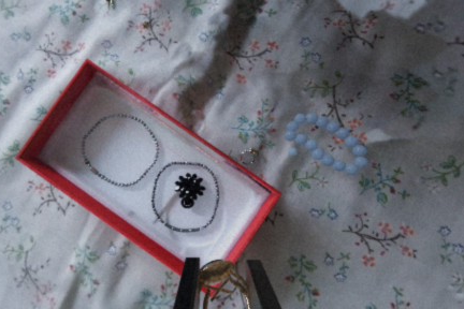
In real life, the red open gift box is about 0.185 m long.
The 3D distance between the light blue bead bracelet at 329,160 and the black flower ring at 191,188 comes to 0.133 m.
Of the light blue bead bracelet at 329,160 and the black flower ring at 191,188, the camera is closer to the black flower ring.
